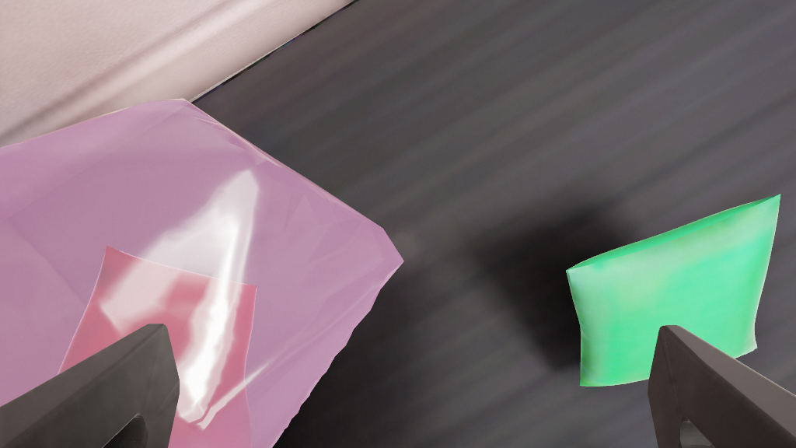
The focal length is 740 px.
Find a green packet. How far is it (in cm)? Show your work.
Location: (672, 279)
Opposite edges: (578, 319), (766, 274)
Span in the image = √((766 − 578)² + (319 − 274)²) = 193 px
Real span ≈ 4.2 cm
Distance = focal length × real span / span in the image = 740 × 4.2 / 193 = 16.1 cm
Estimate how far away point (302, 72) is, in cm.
21.7
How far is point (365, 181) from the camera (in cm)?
21.6
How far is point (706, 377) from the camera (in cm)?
9.5
